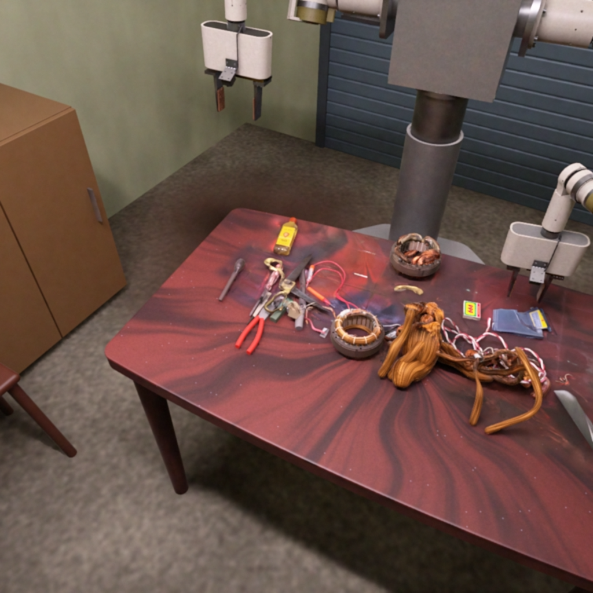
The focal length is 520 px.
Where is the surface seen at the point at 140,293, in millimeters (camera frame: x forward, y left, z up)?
(2316, 695, 14)

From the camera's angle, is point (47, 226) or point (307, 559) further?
point (47, 226)

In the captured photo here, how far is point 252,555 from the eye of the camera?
1537mm

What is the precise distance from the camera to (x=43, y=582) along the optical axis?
1477mm

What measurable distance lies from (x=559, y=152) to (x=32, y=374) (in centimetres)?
258.8

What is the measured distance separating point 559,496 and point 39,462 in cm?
156.7

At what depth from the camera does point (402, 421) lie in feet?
3.408

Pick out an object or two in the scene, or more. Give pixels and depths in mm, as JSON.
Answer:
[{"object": "red handled pliers", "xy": [263, 318], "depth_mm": 1218}, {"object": "scissors", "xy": [290, 286], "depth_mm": 1272}, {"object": "translucent plastic sleeve", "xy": [502, 321], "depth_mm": 1226}, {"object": "motor stator", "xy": [411, 241], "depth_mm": 1369}]

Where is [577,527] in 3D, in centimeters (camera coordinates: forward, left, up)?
(89.5, -48.3, -39.7)

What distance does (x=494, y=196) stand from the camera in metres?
2.887

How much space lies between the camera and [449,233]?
2.658 m

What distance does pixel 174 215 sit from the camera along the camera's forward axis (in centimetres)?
273.6

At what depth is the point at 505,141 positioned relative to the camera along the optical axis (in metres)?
2.669

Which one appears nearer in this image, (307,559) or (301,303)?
(301,303)

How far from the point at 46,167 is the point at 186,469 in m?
1.100

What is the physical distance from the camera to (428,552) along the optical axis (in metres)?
1.548

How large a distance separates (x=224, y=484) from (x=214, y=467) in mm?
70

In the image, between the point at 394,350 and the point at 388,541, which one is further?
the point at 388,541
